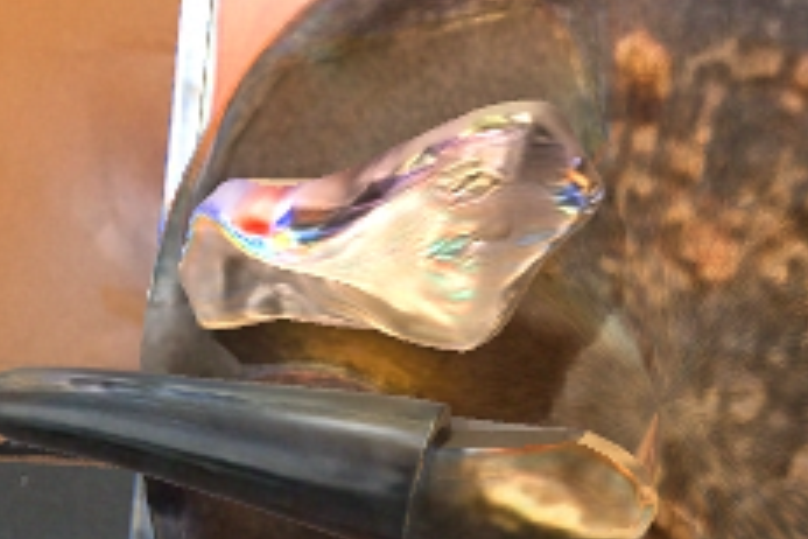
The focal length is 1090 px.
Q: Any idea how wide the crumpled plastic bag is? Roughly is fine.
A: 6 cm
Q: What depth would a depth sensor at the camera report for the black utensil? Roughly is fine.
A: 30 cm
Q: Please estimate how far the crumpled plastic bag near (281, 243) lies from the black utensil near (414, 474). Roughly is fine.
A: 7 cm
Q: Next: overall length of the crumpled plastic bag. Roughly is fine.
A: 14 cm
